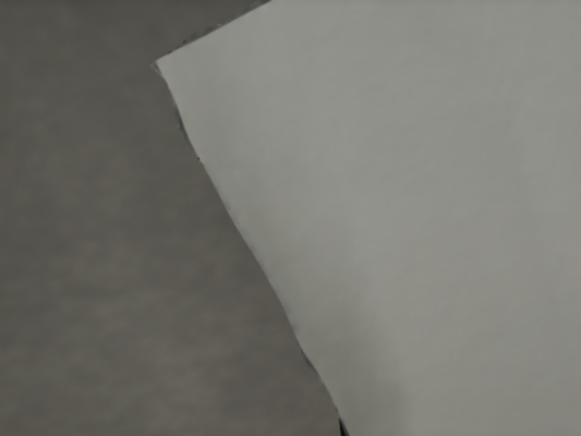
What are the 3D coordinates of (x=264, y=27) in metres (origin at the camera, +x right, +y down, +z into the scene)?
(-0.002, -0.018, 0.077)

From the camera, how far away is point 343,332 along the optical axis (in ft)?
0.280

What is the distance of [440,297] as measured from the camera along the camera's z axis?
0.276ft

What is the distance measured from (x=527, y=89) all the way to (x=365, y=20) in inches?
0.68

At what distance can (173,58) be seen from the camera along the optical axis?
78 millimetres

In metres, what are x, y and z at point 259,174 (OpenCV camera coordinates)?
(-0.003, -0.004, 0.081)

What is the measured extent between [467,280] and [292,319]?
19mm

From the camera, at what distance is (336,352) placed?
86 mm

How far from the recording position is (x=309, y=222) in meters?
0.082

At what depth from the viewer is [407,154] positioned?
3.16 inches

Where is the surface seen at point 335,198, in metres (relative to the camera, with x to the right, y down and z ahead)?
(0.005, -0.002, 0.081)

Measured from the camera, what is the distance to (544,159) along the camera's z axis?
0.264 ft

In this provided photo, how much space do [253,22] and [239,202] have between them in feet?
0.058

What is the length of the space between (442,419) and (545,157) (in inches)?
1.19

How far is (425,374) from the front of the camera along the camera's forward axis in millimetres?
87

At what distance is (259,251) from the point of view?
0.272 feet
